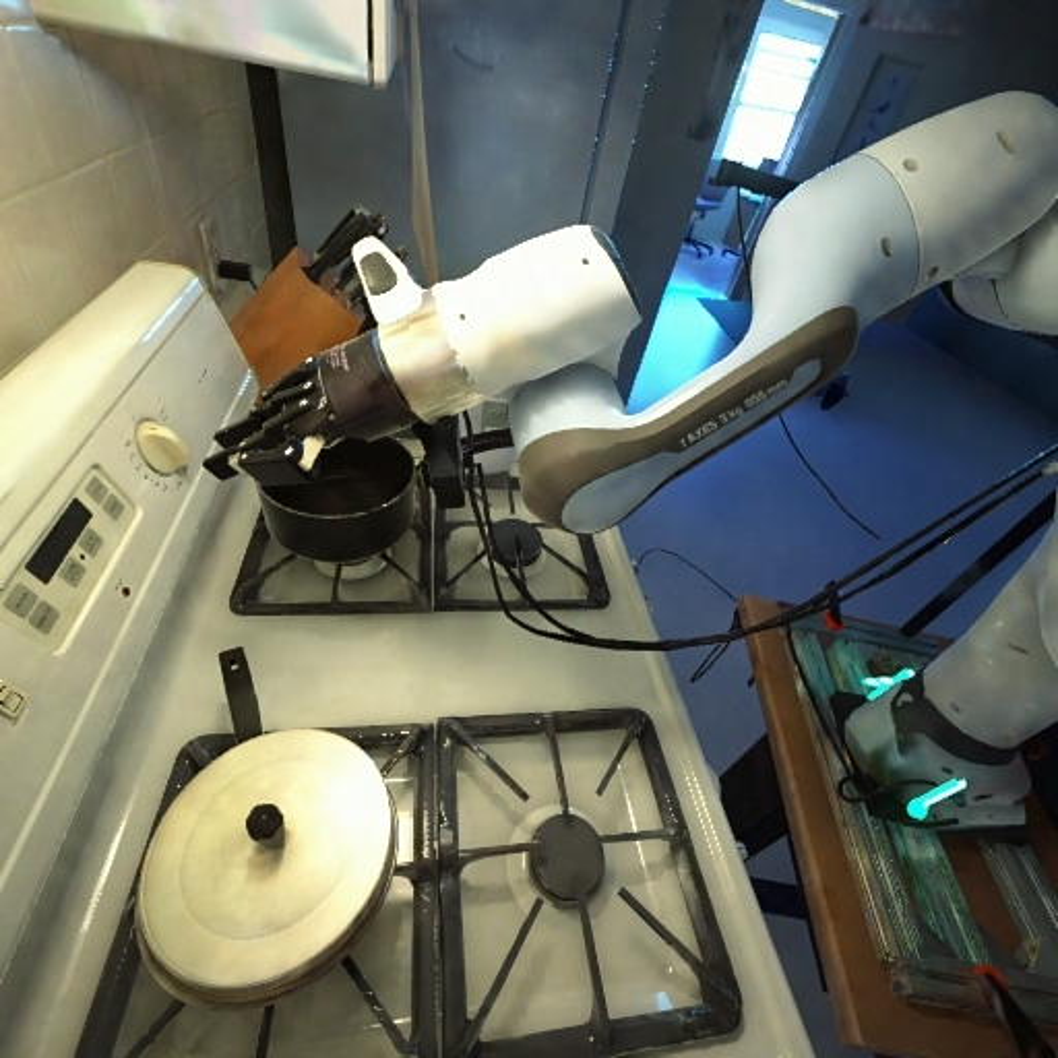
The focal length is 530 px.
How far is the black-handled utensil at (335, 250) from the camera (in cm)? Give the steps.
Physical span ≈ 12.5 cm
Edge pixels: (308, 278), (369, 217)
Apparent span = √((369 − 308)² + (278 − 217)²) = 86 px
Distance from the camera = focal length × physical span ÷ apparent span = 530 × 12.5 ÷ 86 = 77.0 cm
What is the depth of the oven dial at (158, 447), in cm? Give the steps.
Physical span ≈ 3.5 cm
Edge pixels: (144, 462), (173, 434)
Apparent span = √((173 − 144)² + (462 − 434)²) = 40 px
Distance from the camera = focal length × physical span ÷ apparent span = 530 × 3.5 ÷ 40 = 46.4 cm
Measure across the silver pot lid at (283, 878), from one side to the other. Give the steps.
Physical span ≈ 15.2 cm
Edge pixels: (188, 783), (345, 940)
Apparent span = √((345 − 188)² + (940 − 783)²) = 222 px
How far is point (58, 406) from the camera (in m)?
0.396
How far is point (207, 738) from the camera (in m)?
0.486
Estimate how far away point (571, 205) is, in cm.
131.3
